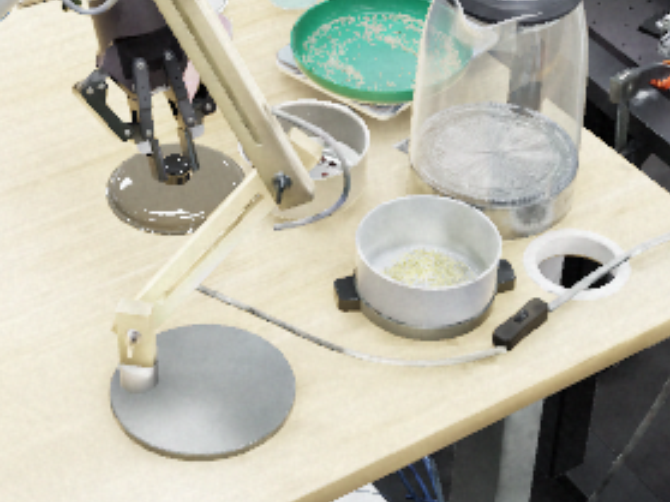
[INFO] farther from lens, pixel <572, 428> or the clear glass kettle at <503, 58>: pixel <572, 428>
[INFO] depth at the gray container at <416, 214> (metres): 1.45
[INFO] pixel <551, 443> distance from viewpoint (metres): 2.19
